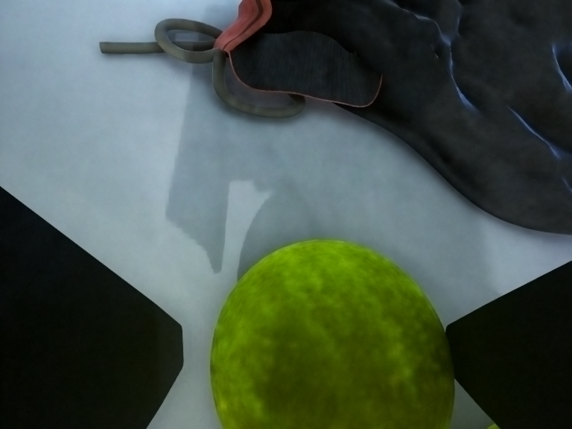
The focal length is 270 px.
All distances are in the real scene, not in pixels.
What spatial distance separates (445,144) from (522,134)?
0.108 feet

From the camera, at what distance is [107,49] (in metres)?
0.15

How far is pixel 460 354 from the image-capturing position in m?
0.07

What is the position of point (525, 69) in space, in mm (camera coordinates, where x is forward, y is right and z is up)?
(134, 117, 71)

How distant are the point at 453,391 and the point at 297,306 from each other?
0.04 metres

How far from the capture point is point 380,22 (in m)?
0.13

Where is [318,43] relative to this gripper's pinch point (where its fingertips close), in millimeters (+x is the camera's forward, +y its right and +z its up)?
(63, 9, 121)

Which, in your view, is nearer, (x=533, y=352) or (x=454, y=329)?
(x=533, y=352)

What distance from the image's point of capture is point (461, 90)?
0.488 feet

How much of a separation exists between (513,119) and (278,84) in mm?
122

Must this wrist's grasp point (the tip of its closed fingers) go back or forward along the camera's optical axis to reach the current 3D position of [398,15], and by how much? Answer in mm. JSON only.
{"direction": "forward", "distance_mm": 50}

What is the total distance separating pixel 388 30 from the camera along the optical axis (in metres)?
0.13

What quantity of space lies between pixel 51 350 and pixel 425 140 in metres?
0.17

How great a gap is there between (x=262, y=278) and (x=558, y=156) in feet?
0.56

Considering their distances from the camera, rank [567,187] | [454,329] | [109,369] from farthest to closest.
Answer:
1. [567,187]
2. [454,329]
3. [109,369]

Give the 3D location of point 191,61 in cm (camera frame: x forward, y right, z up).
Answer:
(14.7, -5.1, 8.2)

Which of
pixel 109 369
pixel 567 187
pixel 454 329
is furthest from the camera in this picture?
pixel 567 187

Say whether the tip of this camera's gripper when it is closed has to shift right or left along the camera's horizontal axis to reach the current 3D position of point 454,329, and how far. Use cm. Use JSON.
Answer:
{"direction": "right", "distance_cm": 3.5}

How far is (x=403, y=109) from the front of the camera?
153 mm

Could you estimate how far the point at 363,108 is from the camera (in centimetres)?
15.9

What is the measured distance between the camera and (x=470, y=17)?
0.459 feet

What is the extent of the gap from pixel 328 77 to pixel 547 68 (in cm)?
10.4

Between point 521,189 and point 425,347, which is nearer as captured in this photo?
point 425,347

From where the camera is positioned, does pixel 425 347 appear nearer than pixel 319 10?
Yes

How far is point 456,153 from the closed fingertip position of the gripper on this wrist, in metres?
0.14

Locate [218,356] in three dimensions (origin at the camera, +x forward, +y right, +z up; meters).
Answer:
(0.064, -0.016, -0.033)

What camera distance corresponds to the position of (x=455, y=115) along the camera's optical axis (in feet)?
0.46
